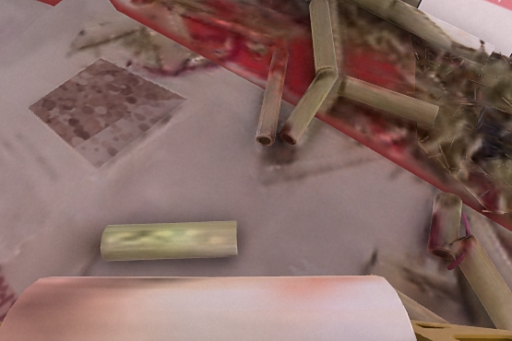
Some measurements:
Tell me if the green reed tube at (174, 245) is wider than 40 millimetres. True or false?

false

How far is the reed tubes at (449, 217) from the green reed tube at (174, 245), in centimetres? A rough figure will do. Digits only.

14

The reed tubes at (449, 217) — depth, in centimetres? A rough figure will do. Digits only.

19

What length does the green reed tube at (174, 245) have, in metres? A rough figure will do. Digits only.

0.07

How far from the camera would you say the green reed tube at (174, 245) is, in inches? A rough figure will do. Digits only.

7

